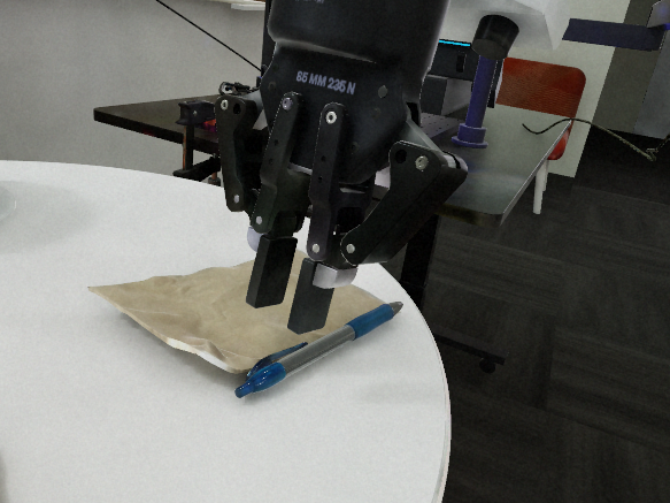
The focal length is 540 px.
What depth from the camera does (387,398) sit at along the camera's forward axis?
0.281m

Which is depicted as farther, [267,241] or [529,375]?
[529,375]

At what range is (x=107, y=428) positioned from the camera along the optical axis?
9.34 inches

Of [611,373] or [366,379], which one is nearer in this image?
[366,379]

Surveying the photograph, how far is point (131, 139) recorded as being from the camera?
191.8cm

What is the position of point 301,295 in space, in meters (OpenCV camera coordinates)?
(-0.015, 0.020, 0.252)

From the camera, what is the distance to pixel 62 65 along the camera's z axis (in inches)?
62.13

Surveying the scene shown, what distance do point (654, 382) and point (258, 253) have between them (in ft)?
5.957

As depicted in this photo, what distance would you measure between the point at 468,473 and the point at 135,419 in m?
1.169

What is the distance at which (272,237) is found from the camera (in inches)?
10.59

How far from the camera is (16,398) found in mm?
247

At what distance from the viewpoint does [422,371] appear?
0.308 meters

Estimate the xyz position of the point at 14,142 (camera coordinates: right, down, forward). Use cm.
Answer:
(-89.6, -30.5, 150.3)

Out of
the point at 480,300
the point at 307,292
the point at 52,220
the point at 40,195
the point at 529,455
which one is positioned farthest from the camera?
the point at 480,300

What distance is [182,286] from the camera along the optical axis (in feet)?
1.119

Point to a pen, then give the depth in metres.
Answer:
(261,378), 0.268 metres

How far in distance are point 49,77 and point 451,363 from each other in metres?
1.448

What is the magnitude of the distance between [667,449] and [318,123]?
1576mm
